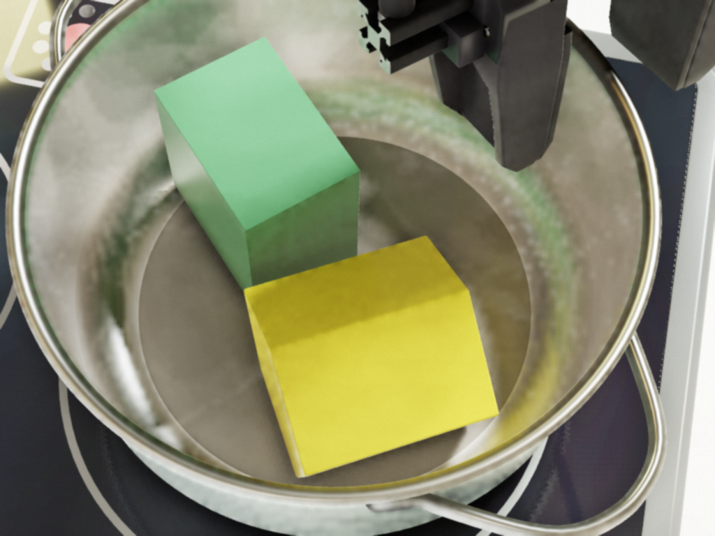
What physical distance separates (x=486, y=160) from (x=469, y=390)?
0.241 feet

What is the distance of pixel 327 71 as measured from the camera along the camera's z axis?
30.6 cm

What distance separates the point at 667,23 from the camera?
25.8 centimetres

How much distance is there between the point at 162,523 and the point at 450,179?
0.102 m

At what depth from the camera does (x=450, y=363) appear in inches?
9.78

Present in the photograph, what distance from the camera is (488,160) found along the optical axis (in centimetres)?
30.5

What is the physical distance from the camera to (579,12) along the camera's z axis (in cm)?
33.3

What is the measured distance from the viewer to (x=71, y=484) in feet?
0.894

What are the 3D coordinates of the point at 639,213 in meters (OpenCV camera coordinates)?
(0.052, -0.010, 0.245)

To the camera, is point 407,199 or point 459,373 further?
point 407,199

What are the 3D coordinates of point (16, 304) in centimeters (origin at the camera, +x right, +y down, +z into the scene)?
(-7.5, 0.8, 29.1)

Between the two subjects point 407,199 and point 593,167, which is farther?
point 407,199

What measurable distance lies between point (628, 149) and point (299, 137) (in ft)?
0.211

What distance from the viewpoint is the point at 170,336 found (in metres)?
0.287

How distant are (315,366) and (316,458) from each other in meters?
0.018

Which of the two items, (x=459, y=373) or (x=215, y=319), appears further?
(x=215, y=319)

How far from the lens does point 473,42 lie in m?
0.222

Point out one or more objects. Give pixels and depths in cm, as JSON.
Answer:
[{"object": "yellow block", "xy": [394, 326], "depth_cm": 24.5}, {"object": "green block", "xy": [256, 199], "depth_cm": 25.7}]
